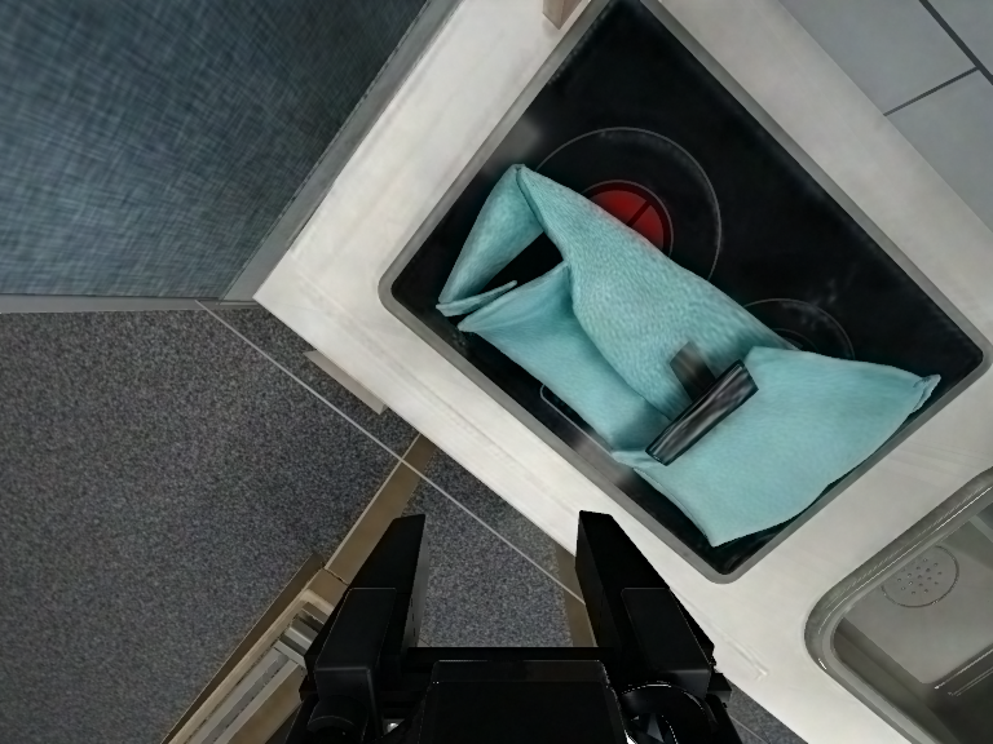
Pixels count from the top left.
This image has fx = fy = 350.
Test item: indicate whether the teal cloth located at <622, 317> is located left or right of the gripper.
Right.
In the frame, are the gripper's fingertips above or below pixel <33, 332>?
Below.
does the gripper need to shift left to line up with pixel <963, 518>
No.
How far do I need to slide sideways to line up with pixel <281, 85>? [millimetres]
187 millimetres left.
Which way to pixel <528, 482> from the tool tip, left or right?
Right.
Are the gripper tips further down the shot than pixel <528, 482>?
Yes.
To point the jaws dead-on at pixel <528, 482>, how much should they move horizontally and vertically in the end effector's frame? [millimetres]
16 millimetres right; 26 millimetres down.
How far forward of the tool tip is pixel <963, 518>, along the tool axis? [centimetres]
Around 6.6 centimetres.
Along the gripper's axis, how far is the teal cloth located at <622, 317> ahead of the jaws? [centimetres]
Around 6.6 centimetres.
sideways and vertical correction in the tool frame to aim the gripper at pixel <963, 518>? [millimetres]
262 millimetres right; 38 millimetres down.
